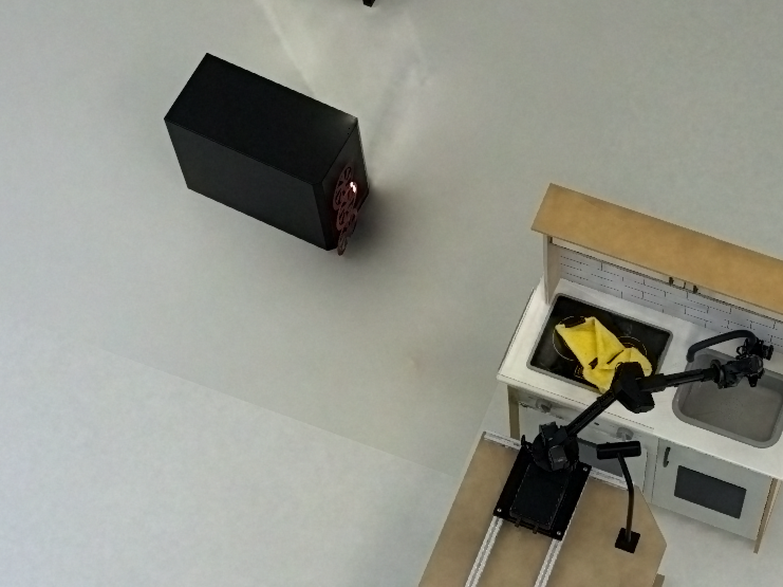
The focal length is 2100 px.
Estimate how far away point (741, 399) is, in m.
4.658
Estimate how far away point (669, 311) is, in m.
4.667
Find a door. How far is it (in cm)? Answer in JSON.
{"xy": [729, 509], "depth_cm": 478.3}
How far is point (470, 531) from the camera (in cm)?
447.9
